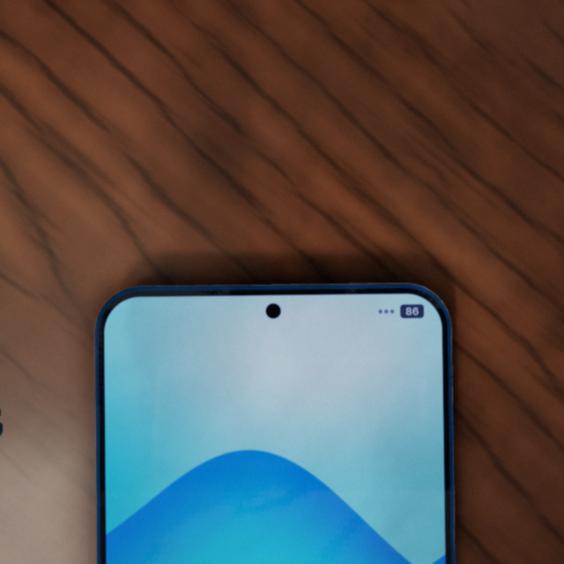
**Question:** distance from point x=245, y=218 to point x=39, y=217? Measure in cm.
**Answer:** 4.7cm

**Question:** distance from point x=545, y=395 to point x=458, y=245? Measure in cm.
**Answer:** 3.9cm

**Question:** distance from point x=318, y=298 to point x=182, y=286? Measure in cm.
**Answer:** 2.9cm

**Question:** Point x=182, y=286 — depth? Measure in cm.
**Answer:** 13.8cm

